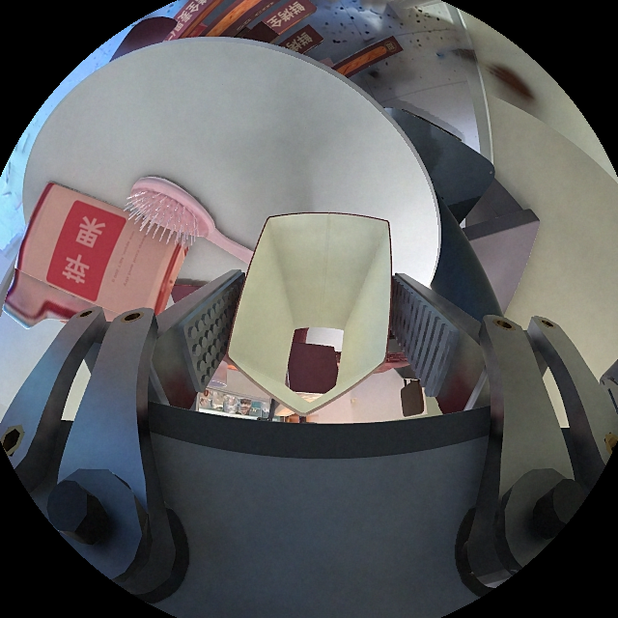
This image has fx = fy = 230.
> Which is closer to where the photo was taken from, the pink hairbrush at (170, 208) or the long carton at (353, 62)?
pink hairbrush
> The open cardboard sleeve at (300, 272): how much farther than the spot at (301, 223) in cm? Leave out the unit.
3.8
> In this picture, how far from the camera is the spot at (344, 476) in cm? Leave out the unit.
1.8
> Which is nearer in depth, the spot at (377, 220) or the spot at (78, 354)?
spot at (78, 354)
